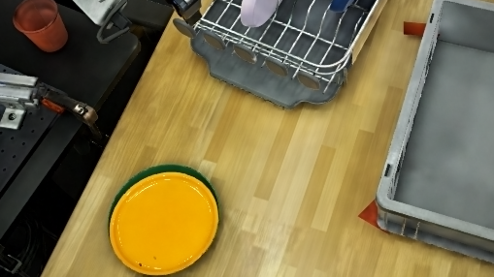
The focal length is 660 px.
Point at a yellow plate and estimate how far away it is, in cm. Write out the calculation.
Location: (183, 224)
Endpoints: (109, 223), (218, 223)
Size in pixels = 218 - 109 = 109 px
Real size ~ 17.8 cm
Depth = focal length * real size / size in pixels = 660 * 17.8 / 109 = 107.8 cm
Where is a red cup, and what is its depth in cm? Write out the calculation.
Location: (31, 22)
Endpoints: (22, 1), (64, 43)
Size in pixels = sqrt((64 - 22)**2 + (43 - 1)**2) = 59 px
Real size ~ 10.4 cm
Depth = focal length * real size / size in pixels = 660 * 10.4 / 59 = 116.3 cm
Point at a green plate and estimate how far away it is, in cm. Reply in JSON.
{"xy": [131, 182], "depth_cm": 110.4}
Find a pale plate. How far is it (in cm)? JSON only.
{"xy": [254, 12], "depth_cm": 106.8}
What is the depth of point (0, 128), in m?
1.129
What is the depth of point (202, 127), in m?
1.162
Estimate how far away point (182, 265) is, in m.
1.017
